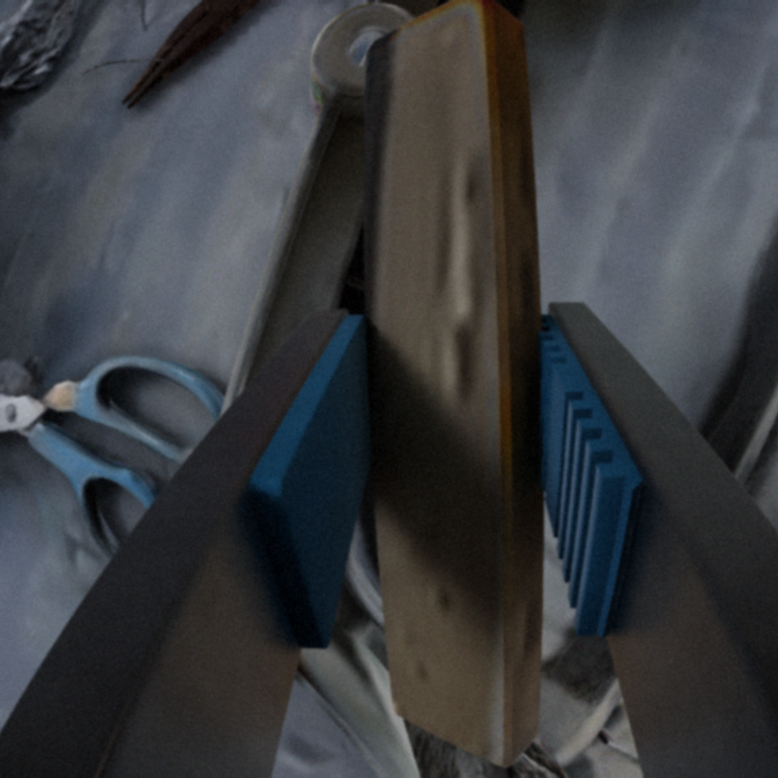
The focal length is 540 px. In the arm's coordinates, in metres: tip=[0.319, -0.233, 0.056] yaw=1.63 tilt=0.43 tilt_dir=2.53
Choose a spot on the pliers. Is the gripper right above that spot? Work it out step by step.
Pliers: at (224, 15)
Spot straight below the gripper: (383, 357)
Gap right in the image ≈ -0.068 m
Gap up in the image ≈ 0.172 m
Image right, in the arm's axes = (cos(yaw), sin(yaw)) = (cos(1.63), sin(1.63)) = (-0.059, 0.998)
Image up, in the arm's axes = (-sin(yaw), cos(yaw)) = (-0.998, -0.059)
Move = gap right × image right + gap up × image up = -0.068 × (-0.059, 0.998) + 0.172 × (-0.998, -0.059) = (-0.168, -0.078) m
Goal = tip + move = (0.319, -0.233) + (-0.168, -0.078) = (0.151, -0.311) m
Distance to move = √((-0.168)² + (-0.078)²) = 0.185 m
Lined up (within 0.02 m)? 0.185 ≥ 0.02, so no
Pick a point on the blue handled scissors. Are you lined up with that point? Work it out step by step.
Blue handled scissors: at (70, 462)
Spot straight below the gripper: (383, 357)
Gap right in the image ≈ -0.133 m
Gap up in the image ≈ -0.038 m
Image right, in the arm's axes = (cos(yaw), sin(yaw)) = (cos(1.63), sin(1.63)) = (-0.059, 0.998)
Image up, in the arm's axes = (-sin(yaw), cos(yaw)) = (-0.998, -0.059)
Move = gap right × image right + gap up × image up = -0.133 × (-0.059, 0.998) + (-0.038) × (-0.998, -0.059) = (0.046, -0.130) m
Goal = tip + move = (0.319, -0.233) + (0.046, -0.130) = (0.365, -0.363) m
Distance to move = √(0.046² + (-0.130)²) = 0.138 m
Lined up (within 0.02 m)? 0.138 ≥ 0.02, so no
